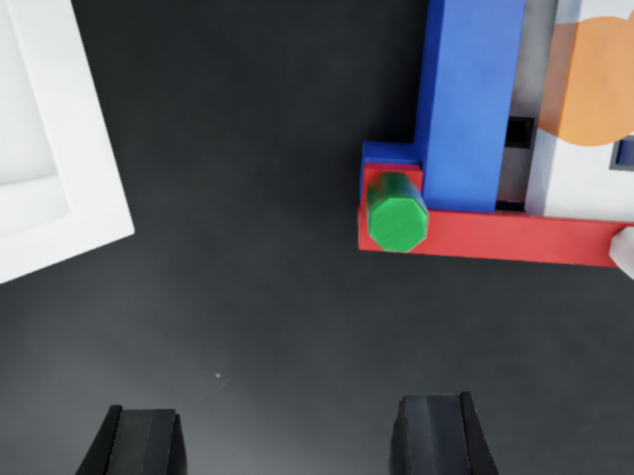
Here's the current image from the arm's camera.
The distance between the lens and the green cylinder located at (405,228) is 15.1 centimetres.
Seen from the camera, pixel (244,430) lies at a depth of 25.6 centimetres.
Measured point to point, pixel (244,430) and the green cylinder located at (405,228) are 14.1 centimetres apart.
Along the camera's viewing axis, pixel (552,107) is 18.1 centimetres out.
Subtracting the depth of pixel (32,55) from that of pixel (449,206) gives 2.9 centimetres.
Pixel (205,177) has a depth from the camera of 22.6 centimetres.
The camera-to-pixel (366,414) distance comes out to 25.0 centimetres.
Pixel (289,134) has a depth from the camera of 21.9 centimetres.
